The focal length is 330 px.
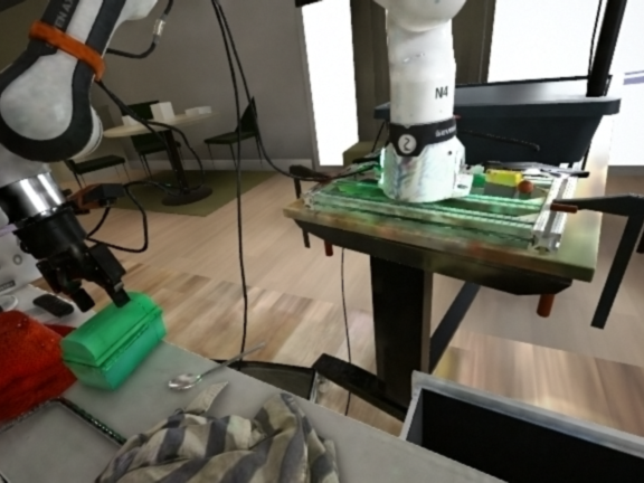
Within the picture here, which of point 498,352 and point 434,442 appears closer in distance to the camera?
point 434,442

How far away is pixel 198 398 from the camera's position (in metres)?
0.442

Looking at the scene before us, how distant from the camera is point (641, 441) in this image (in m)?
0.591

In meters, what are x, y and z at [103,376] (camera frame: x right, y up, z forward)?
(-0.334, -0.206, 0.496)

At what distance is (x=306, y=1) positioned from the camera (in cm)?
96.6

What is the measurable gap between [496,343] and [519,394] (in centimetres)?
21.9

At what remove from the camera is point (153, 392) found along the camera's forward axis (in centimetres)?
50.5

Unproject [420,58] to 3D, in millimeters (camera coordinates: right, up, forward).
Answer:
(163, 301, 560)

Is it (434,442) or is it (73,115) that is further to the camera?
(434,442)

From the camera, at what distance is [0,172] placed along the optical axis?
1.336 ft

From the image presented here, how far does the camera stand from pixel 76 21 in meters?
0.366

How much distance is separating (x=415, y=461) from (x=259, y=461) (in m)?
0.179

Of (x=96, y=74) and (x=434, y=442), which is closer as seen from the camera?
(x=96, y=74)

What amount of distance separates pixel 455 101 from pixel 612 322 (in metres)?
1.110

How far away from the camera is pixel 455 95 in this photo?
981 mm

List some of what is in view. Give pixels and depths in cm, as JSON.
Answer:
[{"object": "spoon", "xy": [185, 382], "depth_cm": 51.5}, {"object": "green box", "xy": [94, 352], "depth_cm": 48.3}]

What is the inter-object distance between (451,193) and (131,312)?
606 mm

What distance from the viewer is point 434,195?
24.91 inches
